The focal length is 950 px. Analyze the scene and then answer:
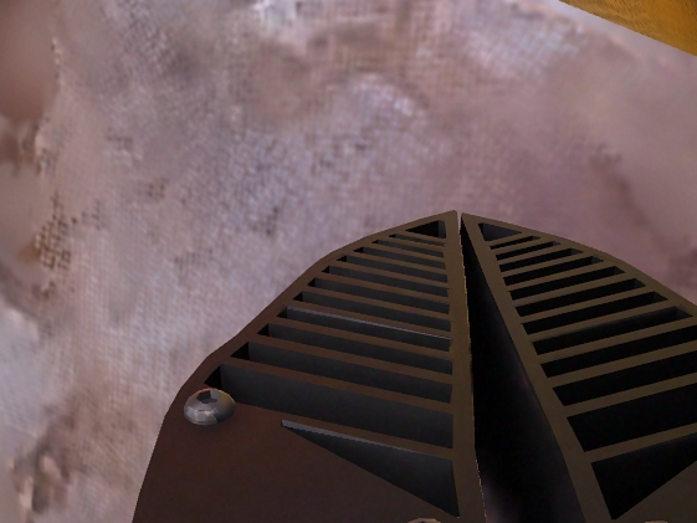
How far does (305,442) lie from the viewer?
68 mm

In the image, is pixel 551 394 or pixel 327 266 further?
pixel 327 266

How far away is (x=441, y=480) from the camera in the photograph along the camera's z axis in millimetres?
67

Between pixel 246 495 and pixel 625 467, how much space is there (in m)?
0.03

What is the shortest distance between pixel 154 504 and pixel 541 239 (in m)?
0.06

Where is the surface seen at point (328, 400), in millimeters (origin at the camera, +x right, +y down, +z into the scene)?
(-2, 11, 75)

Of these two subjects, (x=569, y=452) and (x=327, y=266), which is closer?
(x=569, y=452)

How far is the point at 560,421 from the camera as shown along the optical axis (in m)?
0.07

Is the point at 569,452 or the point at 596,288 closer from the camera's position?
the point at 569,452

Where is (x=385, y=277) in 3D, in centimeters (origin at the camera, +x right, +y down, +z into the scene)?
(0.4, 0.2, 9.3)

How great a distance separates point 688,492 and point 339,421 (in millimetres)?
27

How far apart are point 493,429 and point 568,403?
0.02 meters

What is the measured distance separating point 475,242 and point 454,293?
0.53 inches

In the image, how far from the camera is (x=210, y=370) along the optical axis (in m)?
0.08

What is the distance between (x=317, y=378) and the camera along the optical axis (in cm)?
7.6

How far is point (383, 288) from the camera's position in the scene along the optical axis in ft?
0.30

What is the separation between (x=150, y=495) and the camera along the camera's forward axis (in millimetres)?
63

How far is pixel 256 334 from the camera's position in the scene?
0.08 metres

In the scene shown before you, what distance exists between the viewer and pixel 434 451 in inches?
2.63

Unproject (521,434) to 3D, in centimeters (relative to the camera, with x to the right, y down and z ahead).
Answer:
(1.4, 1.4, 7.9)
